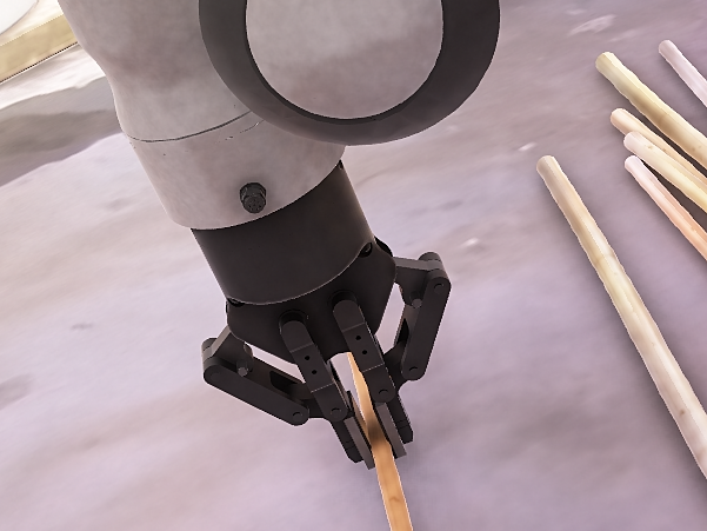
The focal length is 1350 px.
point (x=51, y=284) or point (x=133, y=33) in front: point (x=133, y=33)
point (x=133, y=33) / point (x=681, y=523) distance (inches): 12.5
nearer item, point (x=528, y=27) vs point (x=109, y=112): point (x=528, y=27)
